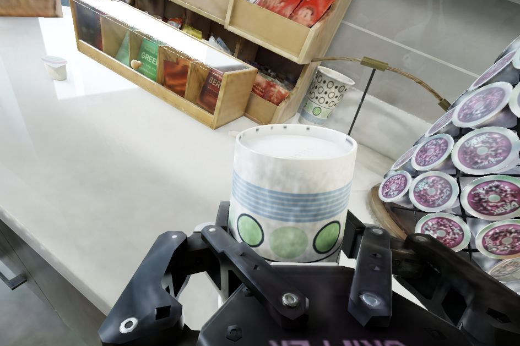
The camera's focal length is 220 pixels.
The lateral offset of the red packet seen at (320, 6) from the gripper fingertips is ten centimetres right.
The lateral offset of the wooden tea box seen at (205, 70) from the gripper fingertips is eight centimetres left.
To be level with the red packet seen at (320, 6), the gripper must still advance thirty centimetres.
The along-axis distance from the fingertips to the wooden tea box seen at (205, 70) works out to twenty-five centimetres.
